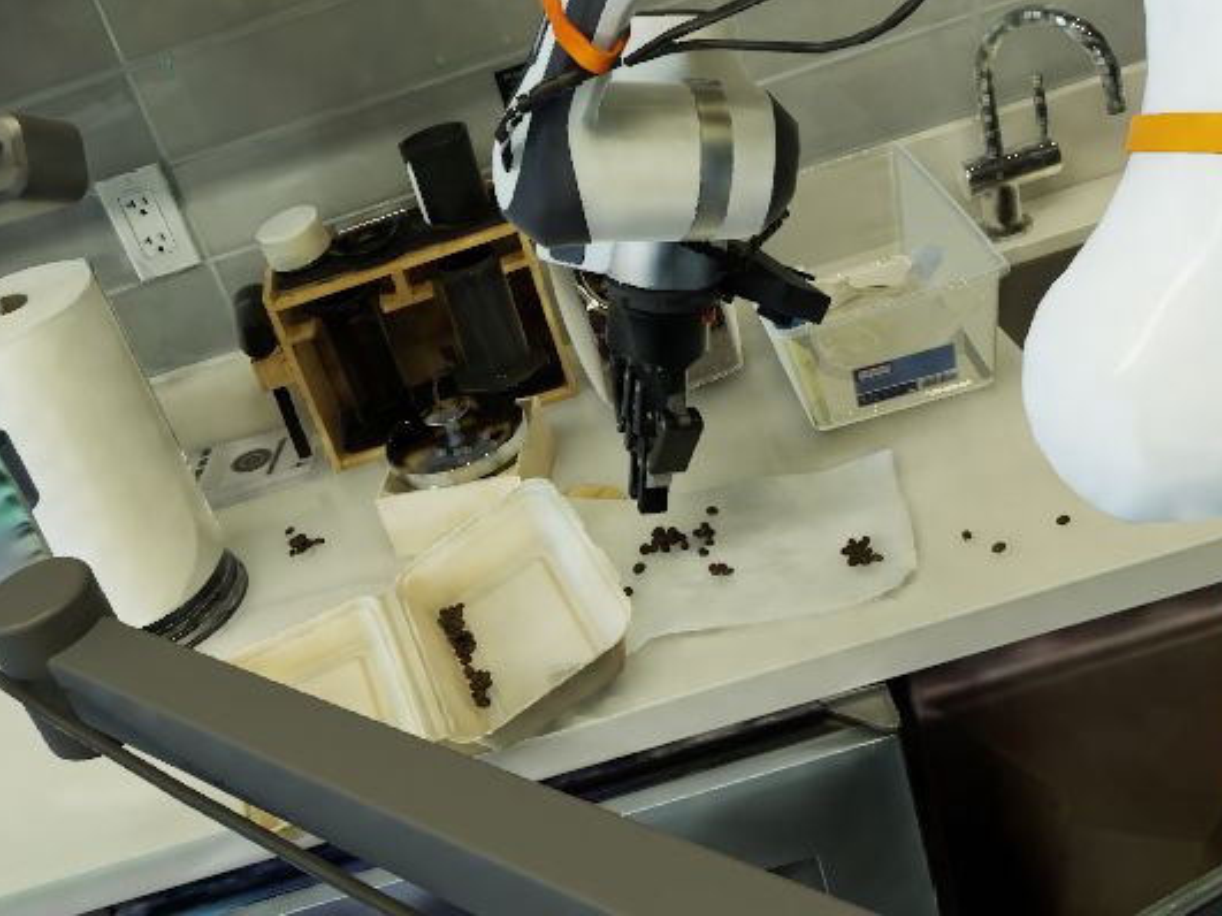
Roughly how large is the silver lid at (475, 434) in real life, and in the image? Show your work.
True size ~ 12.4 cm
Endpoints: (389, 463), (524, 418)
Size in the image = sqrt((524 - 389)**2 + (463 - 418)**2) = 142 px
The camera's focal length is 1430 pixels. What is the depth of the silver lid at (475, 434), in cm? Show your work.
Distance from the camera = focal length * true size / size in the image = 1430 * 12.4 / 142 = 124.9 cm
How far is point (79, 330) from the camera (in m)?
1.115
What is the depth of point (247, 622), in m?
1.242
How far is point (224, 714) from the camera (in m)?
0.340
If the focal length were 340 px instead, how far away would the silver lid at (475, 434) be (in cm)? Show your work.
Distance from the camera = focal length * true size / size in the image = 340 * 12.4 / 142 = 29.7 cm
